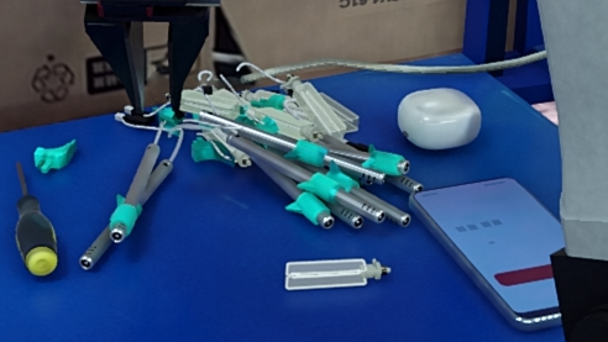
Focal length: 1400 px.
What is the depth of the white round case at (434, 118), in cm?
95.6
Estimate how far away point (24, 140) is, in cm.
98.1
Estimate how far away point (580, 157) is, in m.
0.56
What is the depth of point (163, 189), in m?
0.92
